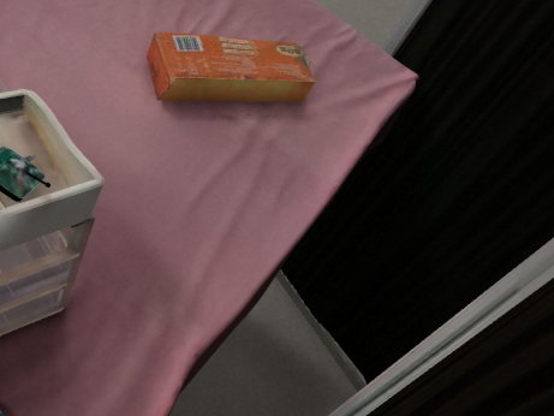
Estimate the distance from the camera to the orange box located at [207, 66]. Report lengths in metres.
1.075 metres

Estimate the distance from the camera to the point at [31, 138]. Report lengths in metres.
0.723 metres

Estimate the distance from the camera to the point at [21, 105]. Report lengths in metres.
0.734 metres

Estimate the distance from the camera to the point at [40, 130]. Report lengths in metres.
0.723 metres

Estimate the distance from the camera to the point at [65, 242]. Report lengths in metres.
0.749 metres

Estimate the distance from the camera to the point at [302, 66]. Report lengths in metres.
1.152 metres

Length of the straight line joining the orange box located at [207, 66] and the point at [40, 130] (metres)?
0.395 metres

